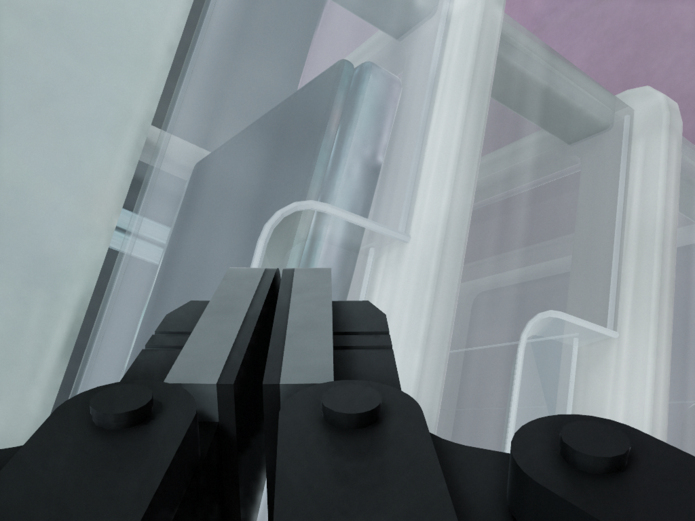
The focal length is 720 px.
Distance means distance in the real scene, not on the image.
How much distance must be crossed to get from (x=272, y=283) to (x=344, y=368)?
2.0 cm

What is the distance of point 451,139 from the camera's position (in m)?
0.140

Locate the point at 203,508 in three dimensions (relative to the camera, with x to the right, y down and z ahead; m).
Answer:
(-0.012, 0.021, 0.062)

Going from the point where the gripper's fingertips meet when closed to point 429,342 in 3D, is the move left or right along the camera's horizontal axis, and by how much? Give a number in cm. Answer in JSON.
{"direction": "right", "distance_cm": 2.4}

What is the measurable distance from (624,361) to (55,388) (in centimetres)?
12.2

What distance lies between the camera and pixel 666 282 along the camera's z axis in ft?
0.543

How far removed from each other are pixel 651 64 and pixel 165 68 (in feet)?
0.764

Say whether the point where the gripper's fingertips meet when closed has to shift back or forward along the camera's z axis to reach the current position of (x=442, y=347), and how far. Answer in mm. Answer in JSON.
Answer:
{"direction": "forward", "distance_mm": 29}

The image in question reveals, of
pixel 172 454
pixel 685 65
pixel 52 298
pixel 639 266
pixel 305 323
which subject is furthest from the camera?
pixel 685 65

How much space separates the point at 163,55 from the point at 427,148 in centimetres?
5.6

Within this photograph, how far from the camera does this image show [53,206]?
0.101m

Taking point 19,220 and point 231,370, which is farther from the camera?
point 19,220

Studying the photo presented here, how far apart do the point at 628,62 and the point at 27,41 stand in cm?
26.3

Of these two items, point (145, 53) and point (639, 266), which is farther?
point (639, 266)

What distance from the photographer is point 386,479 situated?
0.051 metres

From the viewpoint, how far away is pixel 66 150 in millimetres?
103

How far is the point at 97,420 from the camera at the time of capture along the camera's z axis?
58mm

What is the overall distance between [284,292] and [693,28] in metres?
0.253

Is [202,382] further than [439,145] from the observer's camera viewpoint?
No

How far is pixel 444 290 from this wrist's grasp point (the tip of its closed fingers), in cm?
4.2

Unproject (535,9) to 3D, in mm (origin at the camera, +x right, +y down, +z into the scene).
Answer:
(98, -131, 374)

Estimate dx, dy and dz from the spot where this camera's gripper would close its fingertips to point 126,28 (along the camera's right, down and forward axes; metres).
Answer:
(-0.026, -0.049, 0.015)

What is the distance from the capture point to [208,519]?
64 mm

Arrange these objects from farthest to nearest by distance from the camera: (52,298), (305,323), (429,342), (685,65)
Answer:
1. (685,65)
2. (429,342)
3. (52,298)
4. (305,323)

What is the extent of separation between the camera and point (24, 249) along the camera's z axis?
0.318 ft

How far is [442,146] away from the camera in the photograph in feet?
0.466

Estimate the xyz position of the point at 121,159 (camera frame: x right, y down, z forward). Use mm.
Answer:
(-35, -16, 111)
